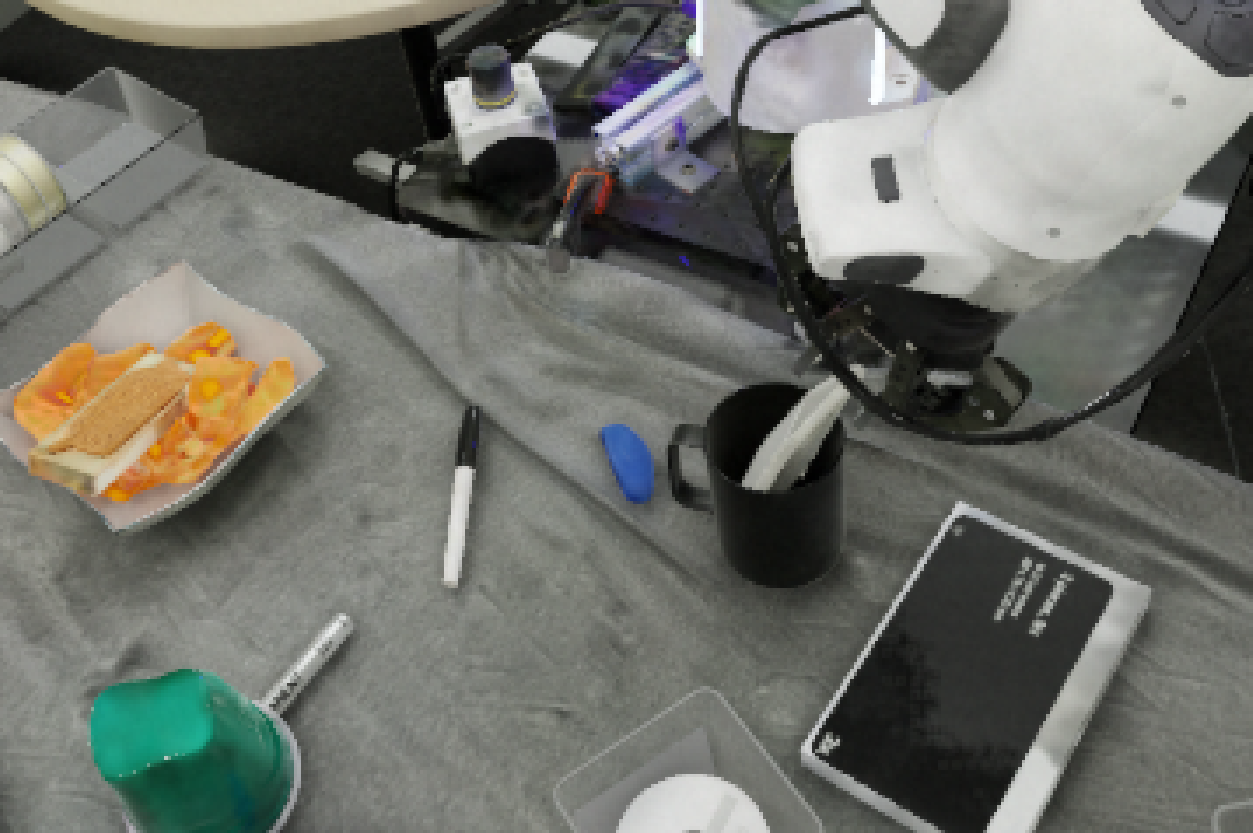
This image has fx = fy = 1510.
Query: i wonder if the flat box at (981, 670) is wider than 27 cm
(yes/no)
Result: no
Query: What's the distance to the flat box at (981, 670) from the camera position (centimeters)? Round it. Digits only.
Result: 85
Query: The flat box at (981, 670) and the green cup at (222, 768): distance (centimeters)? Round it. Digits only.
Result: 42
